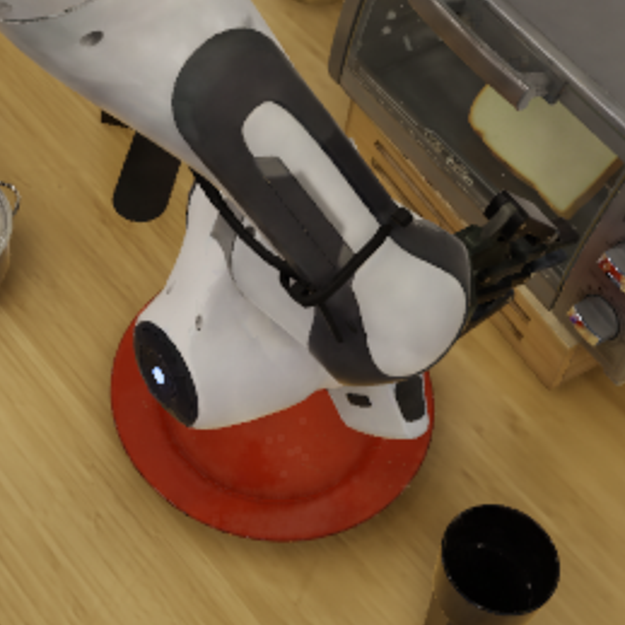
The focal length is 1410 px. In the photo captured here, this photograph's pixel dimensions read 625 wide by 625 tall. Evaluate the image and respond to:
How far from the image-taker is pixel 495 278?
3.213ft

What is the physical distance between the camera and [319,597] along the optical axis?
1.066 m

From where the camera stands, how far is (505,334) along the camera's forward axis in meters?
1.212

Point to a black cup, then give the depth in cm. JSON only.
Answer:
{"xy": [488, 551], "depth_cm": 101.7}

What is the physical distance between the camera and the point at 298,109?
2.129 ft

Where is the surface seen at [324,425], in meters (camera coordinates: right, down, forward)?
(0.008, 0.089, 1.144)

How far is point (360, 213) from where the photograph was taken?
2.299 ft

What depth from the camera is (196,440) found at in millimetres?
1123

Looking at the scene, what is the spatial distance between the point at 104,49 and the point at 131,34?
1.4 cm

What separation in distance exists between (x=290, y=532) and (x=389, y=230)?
411 millimetres

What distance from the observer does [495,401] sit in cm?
118.0

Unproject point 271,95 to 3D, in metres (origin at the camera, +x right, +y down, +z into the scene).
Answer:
(-0.019, -0.099, 0.637)

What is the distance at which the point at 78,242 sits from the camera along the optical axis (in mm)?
1218

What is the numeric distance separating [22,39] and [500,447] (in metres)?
0.646
